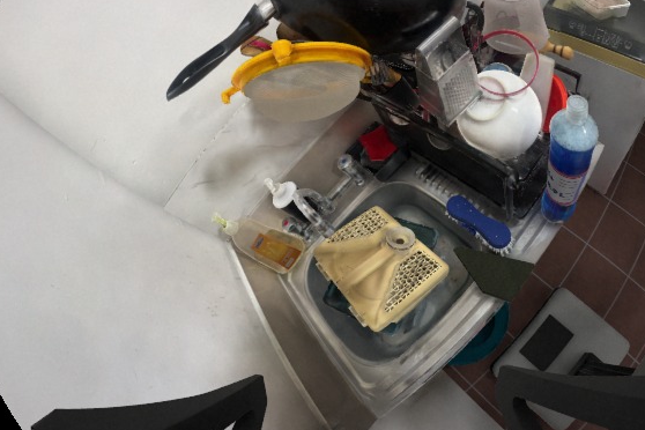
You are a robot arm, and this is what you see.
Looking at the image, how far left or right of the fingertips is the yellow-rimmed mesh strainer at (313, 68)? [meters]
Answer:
Left 0.055 m.
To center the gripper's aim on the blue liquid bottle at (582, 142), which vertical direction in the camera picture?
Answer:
Up.
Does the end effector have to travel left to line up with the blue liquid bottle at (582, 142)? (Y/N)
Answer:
N.
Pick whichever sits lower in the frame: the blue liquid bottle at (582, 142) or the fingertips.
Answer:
The fingertips.
